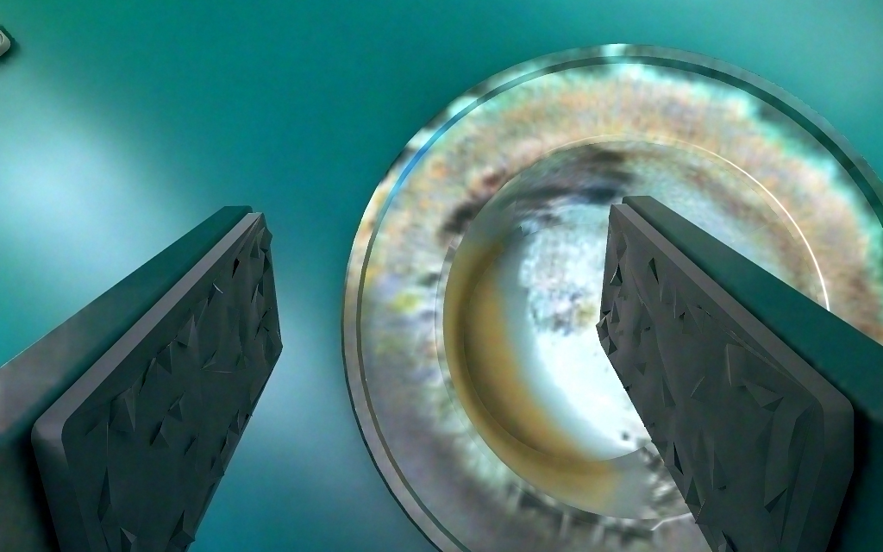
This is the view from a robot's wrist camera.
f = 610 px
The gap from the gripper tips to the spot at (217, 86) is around 9 cm.
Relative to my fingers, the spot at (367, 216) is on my left.
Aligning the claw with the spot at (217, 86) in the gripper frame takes 5 cm to the left and 2 cm up.
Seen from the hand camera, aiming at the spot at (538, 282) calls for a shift down.
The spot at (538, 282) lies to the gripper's right.
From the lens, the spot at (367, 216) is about 10 cm away.
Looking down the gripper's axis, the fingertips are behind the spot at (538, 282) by 3 cm.
